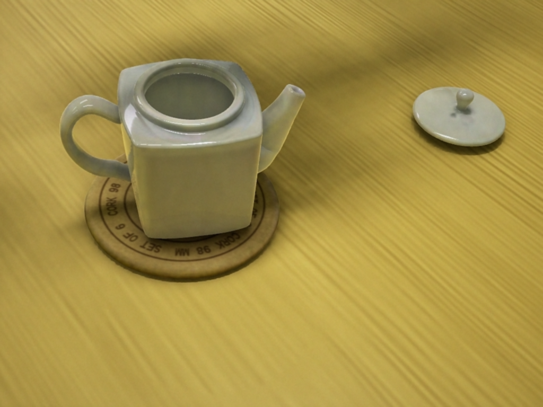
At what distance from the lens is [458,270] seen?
40.1 cm

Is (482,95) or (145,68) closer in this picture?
(145,68)

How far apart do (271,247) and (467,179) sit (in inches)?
4.95

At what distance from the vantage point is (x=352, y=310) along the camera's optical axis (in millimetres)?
377

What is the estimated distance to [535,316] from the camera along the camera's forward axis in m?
0.384

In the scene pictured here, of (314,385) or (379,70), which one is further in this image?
(379,70)

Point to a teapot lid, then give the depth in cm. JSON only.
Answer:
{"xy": [443, 111], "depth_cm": 47.7}

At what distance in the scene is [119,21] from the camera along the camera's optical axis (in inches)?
21.17

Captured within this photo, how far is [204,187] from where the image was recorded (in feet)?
1.200

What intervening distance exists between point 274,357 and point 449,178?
0.529 feet

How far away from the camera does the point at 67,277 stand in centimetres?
37.6

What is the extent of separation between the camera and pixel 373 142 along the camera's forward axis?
1.537 ft

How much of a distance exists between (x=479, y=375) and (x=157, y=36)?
303mm

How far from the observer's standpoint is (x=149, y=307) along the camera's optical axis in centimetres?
36.8

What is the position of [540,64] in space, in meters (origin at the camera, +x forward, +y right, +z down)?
(0.545, 0.182, -0.094)

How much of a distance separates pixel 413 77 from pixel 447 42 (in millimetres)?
54

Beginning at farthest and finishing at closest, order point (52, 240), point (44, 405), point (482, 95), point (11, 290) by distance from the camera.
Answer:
point (482, 95) > point (52, 240) > point (11, 290) > point (44, 405)

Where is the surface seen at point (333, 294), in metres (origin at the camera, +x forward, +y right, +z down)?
(0.382, 0.030, 0.043)
